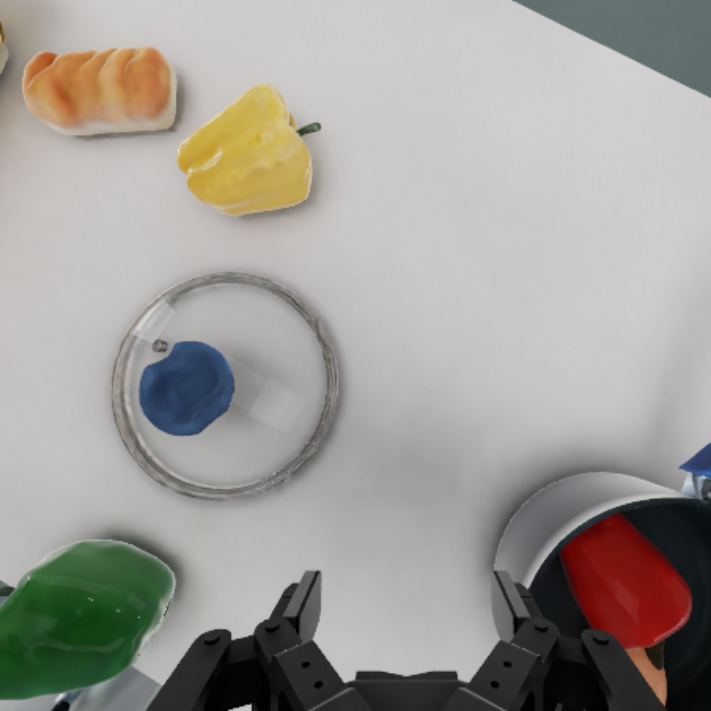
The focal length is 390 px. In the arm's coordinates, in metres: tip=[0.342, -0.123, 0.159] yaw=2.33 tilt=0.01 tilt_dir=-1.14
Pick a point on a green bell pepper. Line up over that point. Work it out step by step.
Green bell pepper: at (58, 633)
Going straight down, the gripper lands at: (408, 508)
Gap right in the picture ≈ -0.200 m
Gap up in the picture ≈ -0.046 m
Picture right, in the arm's axes = (cos(yaw), sin(yaw)) = (cos(2.33), sin(2.33)) = (-0.688, 0.725)
Picture up, in the arm's axes = (-sin(yaw), cos(yaw)) = (-0.725, -0.688)
Move = gap right · picture right + gap up · picture up = -0.200 · (-0.688, 0.725) + (-0.046) · (-0.725, -0.688) = (0.171, -0.113) m
Target = tip + move = (0.342, -0.123) + (0.171, -0.113) = (0.513, -0.236) m
Length of the move = √(0.171² + (-0.113)²) = 0.205 m
Already lined up (within 0.02 m)? 0.205 ≥ 0.02, so no
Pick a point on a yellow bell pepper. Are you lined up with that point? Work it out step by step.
Yellow bell pepper: at (249, 140)
Going straight down, the gripper lands at: (408, 508)
Gap right in the picture ≈ -0.101 m
Gap up in the picture ≈ 0.251 m
Picture right, in the arm's axes = (cos(yaw), sin(yaw)) = (cos(2.33), sin(2.33)) = (-0.688, 0.725)
Picture up, in the arm's axes = (-sin(yaw), cos(yaw)) = (-0.725, -0.688)
Move = gap right · picture right + gap up · picture up = -0.101 · (-0.688, 0.725) + 0.251 · (-0.725, -0.688) = (-0.112, -0.246) m
Target = tip + move = (0.342, -0.123) + (-0.112, -0.246) = (0.230, -0.369) m
Length of the move = √((-0.112)² + (-0.246)²) = 0.270 m
Lined up (within 0.02 m)? 0.270 ≥ 0.02, so no
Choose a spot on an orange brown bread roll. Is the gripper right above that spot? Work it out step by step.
Orange brown bread roll: at (103, 95)
Going straight down, the gripper lands at: (408, 508)
Gap right in the picture ≈ -0.225 m
Gap up in the picture ≈ 0.307 m
Picture right, in the arm's axes = (cos(yaw), sin(yaw)) = (cos(2.33), sin(2.33)) = (-0.688, 0.725)
Picture up, in the arm's axes = (-sin(yaw), cos(yaw)) = (-0.725, -0.688)
Move = gap right · picture right + gap up · picture up = -0.225 · (-0.688, 0.725) + 0.307 · (-0.725, -0.688) = (-0.068, -0.374) m
Target = tip + move = (0.342, -0.123) + (-0.068, -0.374) = (0.274, -0.497) m
Length of the move = √((-0.068)² + (-0.374)²) = 0.380 m
Lined up (within 0.02 m)? 0.380 ≥ 0.02, so no
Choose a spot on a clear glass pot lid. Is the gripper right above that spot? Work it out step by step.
Clear glass pot lid: at (197, 387)
Going straight down, the gripper lands at: (408, 508)
Gap right in the picture ≈ -0.138 m
Gap up in the picture ≈ 0.091 m
Picture right, in the arm's axes = (cos(yaw), sin(yaw)) = (cos(2.33), sin(2.33)) = (-0.688, 0.725)
Picture up, in the arm's axes = (-sin(yaw), cos(yaw)) = (-0.725, -0.688)
Move = gap right · picture right + gap up · picture up = -0.138 · (-0.688, 0.725) + 0.091 · (-0.725, -0.688) = (0.029, -0.163) m
Target = tip + move = (0.342, -0.123) + (0.029, -0.163) = (0.371, -0.286) m
Length of the move = √(0.029² + (-0.163)²) = 0.166 m
Lined up (within 0.02 m)? 0.166 ≥ 0.02, so no
